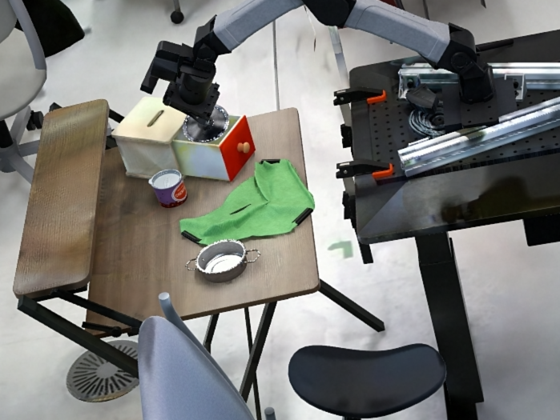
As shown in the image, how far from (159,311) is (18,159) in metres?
1.853

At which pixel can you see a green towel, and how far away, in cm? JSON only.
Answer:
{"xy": [253, 205], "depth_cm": 259.9}

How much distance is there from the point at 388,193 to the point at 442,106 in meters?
0.252

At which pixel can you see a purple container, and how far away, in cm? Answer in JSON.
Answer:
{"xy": [171, 195], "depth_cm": 266.8}

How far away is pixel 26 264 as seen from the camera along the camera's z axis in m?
2.424

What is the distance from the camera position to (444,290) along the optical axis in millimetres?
2768

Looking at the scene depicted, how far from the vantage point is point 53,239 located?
2468 mm

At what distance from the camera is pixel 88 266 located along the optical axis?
2375 millimetres

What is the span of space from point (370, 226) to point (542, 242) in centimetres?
35.0

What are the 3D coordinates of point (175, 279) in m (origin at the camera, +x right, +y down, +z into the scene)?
(-0.199, 0.133, 2.496)

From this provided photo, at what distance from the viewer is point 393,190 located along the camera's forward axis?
2449 millimetres

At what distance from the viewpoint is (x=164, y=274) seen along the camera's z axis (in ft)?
8.262

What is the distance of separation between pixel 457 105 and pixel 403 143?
0.129 m

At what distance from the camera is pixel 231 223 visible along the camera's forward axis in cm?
257.2

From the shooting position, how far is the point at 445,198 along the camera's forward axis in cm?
239.3

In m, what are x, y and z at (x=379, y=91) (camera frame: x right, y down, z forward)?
(0.204, -0.244, 2.683)

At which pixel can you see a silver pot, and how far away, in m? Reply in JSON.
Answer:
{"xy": [220, 254], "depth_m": 2.520}

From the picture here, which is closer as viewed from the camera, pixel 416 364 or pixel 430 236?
pixel 416 364

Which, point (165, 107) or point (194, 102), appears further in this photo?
point (165, 107)

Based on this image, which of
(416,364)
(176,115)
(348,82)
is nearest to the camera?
(416,364)
